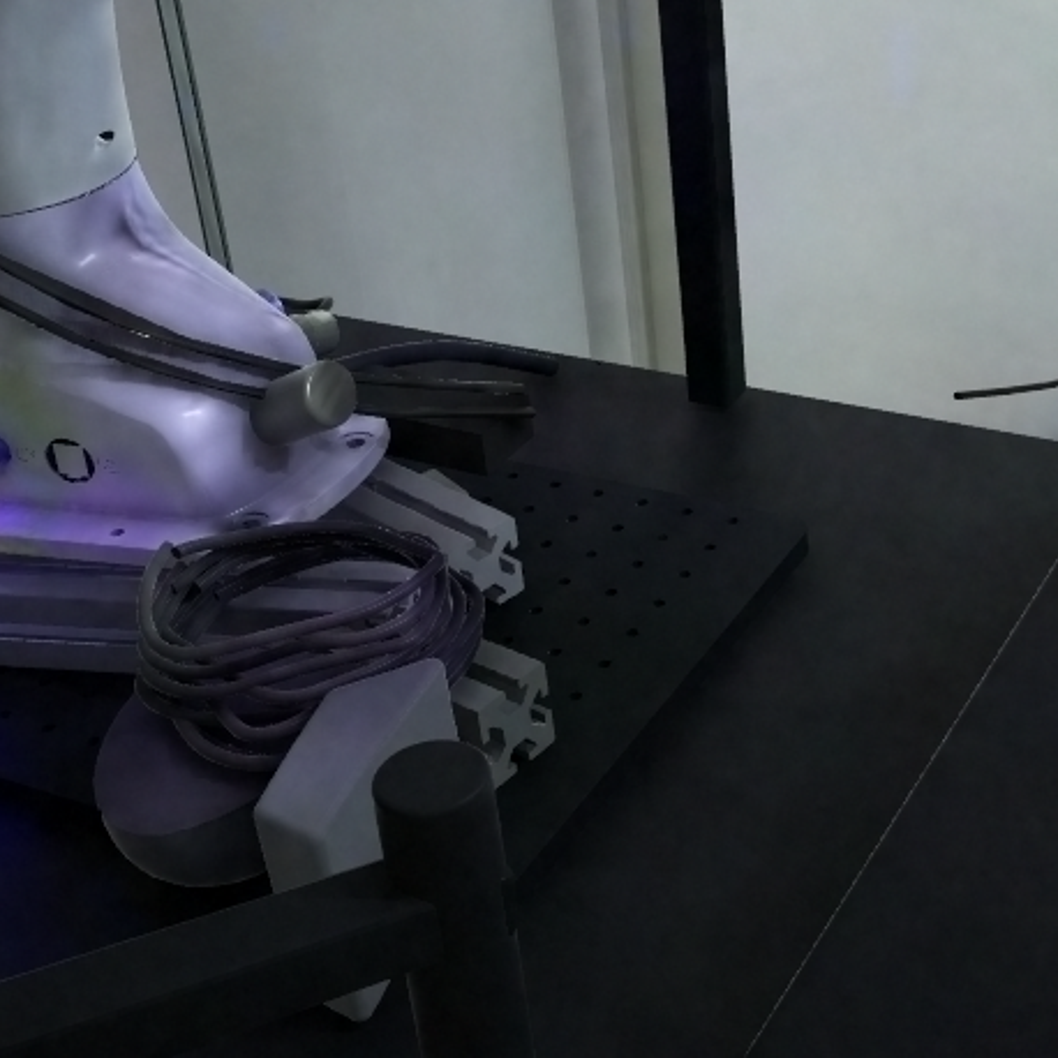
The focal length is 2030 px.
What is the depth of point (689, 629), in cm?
91.7
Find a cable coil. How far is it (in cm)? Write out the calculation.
Pixel: (183, 620)
Edges: (139, 645), (480, 645)
Size in the image = 480 − 139 = 341 px
Actual size ≈ 13.0 cm
Depth = focal length × actual size / size in the image = 2030 × 13.0 / 341 = 77.4 cm
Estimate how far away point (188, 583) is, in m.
0.829
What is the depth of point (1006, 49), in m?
2.102
